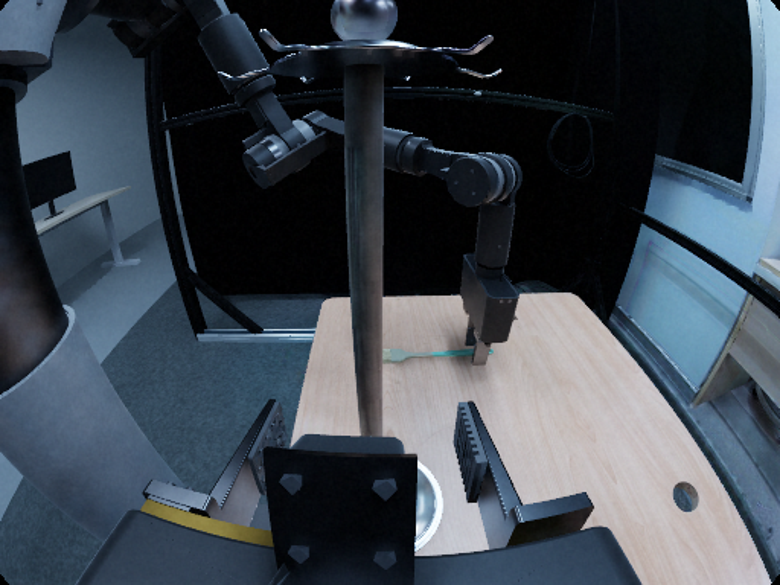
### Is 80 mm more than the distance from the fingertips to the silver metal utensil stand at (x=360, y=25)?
No

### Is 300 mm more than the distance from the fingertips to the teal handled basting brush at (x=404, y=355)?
No

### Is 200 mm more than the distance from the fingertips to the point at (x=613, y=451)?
No

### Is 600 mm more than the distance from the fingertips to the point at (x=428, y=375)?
Yes

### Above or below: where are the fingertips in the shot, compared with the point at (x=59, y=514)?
Above

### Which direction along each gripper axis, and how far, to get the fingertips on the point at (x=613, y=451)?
Right 313 mm, down 208 mm and forward 149 mm

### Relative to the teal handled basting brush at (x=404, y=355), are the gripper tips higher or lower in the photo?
Lower

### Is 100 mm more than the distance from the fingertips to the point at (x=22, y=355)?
No

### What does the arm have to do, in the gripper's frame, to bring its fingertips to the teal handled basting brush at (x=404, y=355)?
Right 32 mm, down 151 mm and forward 360 mm

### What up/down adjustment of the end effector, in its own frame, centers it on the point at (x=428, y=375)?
Down 167 mm

